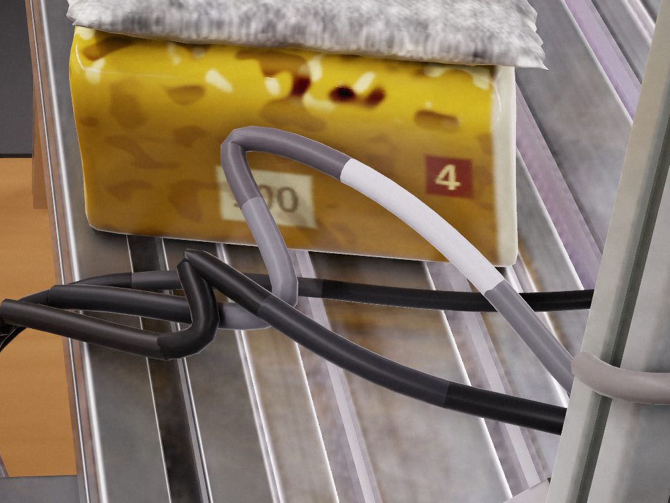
Please determine whether the point at (651,50) is closer to the camera than the point at (495,54). Write 1 for yes and 0 for no. Answer: 1
The point at (608,235) closer than 60 cm to the lens? Write 1 for yes and 0 for no. Answer: 1
In this picture, how far from the camera is the point at (184,94) in centimeters? Round it. Answer: 48 cm
What's the camera depth reading for the point at (451,323) in centimeters? Round it. Answer: 52 cm
What is the direct line distance between the point at (451,323) and the point at (184,94) in centimeters? Round it. Answer: 9 cm
I want to know how far the point at (462,62) is from the camera. (in centimeters) Round it. Answer: 49 cm
In the actual world, the point at (495,54) is how far from the point at (359,36) in centimeters? Round it. Answer: 3 cm
The point at (359,36) — depth in centimeters? Round it. Answer: 48 cm
